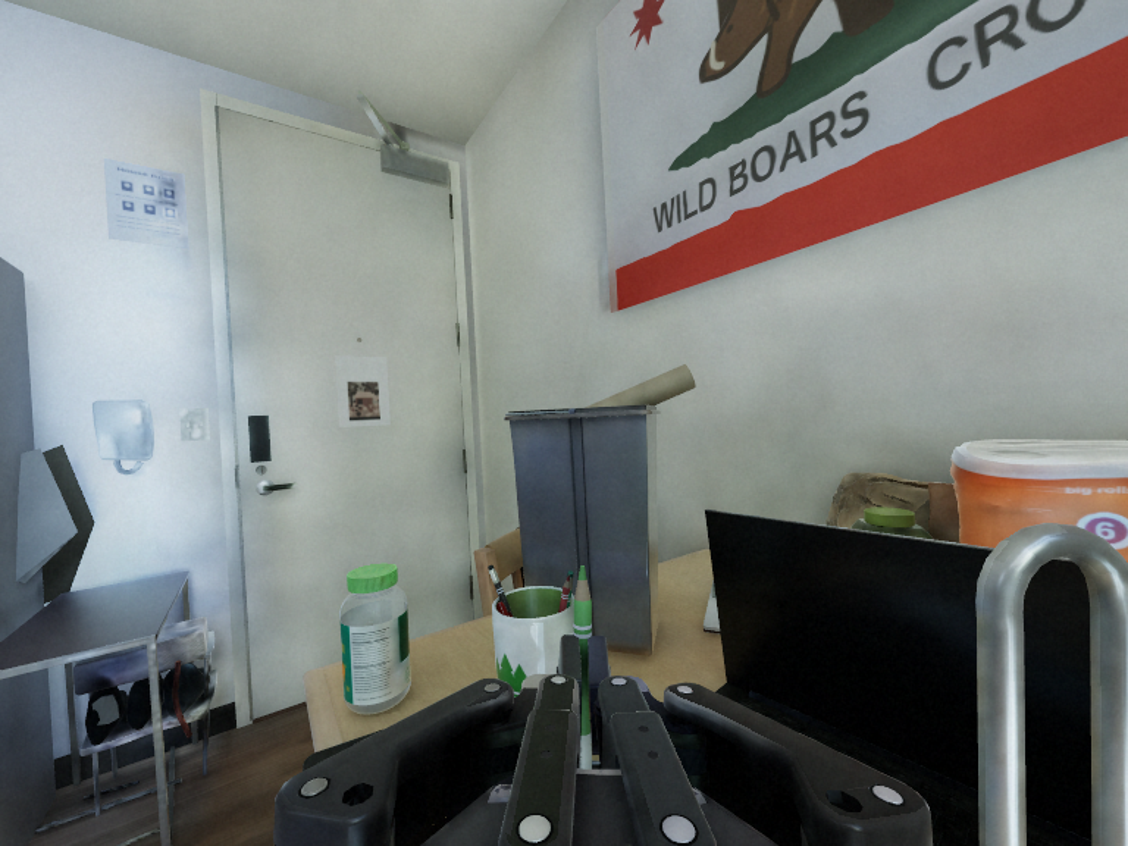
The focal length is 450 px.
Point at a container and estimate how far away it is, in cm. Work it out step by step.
Pixel: (375, 613)
Edge pixels: (372, 593), (378, 712)
Span in the image = √((378 - 372)² + (712 - 593)²) = 119 px
True span ≈ 13.8 cm
Depth = focal length · true span / span in the image = 450 · 13.8 / 119 = 52.2 cm
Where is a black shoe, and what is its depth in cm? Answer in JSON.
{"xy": [99, 723], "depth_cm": 128.3}
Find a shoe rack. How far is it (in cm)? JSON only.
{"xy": [118, 739], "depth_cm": 134.1}
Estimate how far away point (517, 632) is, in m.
0.420
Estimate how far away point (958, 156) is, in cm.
70.8
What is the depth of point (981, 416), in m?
0.701
